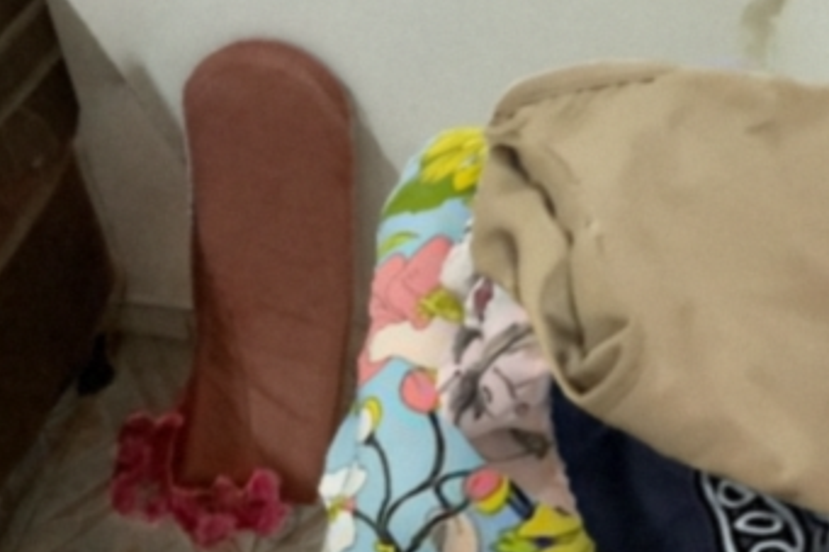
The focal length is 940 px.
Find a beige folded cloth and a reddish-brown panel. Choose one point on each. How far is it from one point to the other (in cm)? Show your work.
Beige folded cloth: at (737, 263), depth ≈ 27.0 cm
Reddish-brown panel: at (251, 297), depth ≈ 140.2 cm
Offset across the image ≈ 38.9 cm
Depth offset = 140.2 − 27.0 = 113.2 cm
Total distance = √(offset across the image² + depth offset²) = √(38.9² + 113.2²) = 119.7 cm
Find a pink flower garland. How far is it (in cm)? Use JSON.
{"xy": [147, 472], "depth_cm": 141.0}
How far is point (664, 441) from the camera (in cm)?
22.9
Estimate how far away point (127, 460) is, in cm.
142.2
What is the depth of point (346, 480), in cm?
30.7
